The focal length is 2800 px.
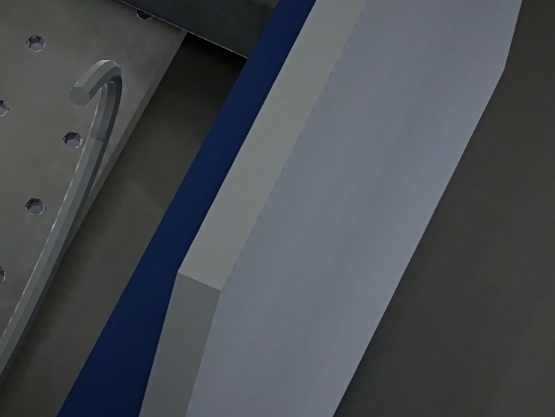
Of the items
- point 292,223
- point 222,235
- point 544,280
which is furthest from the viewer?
point 544,280

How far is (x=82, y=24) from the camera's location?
0.876 m

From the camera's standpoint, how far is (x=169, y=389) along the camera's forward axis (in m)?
0.484

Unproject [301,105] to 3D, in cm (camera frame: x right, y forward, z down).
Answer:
(0.4, 48.1, -1.8)

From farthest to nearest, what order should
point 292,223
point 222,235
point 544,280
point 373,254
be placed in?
point 544,280 → point 373,254 → point 292,223 → point 222,235

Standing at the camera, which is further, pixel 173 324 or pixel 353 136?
pixel 353 136

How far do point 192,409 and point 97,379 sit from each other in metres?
0.150

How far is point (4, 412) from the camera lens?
826 mm

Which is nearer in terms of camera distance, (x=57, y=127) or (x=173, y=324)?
(x=173, y=324)

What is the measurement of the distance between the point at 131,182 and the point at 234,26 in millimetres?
57

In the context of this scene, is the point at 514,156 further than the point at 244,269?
Yes

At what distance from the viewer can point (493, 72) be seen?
2.484 feet

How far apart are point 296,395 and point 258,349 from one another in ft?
0.300

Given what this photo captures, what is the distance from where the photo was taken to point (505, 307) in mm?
850

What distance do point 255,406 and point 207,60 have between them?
0.327 m

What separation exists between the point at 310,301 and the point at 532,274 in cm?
28.0

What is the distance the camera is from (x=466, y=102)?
72.2cm

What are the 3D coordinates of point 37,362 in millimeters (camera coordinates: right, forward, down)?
(-72, 834, 46)

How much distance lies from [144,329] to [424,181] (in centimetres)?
9.5

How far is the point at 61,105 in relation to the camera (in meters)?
0.863

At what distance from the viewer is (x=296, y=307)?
567 millimetres

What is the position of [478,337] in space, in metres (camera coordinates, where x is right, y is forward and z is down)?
(0.061, 0.845, 0.039)

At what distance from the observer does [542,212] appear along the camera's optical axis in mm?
865
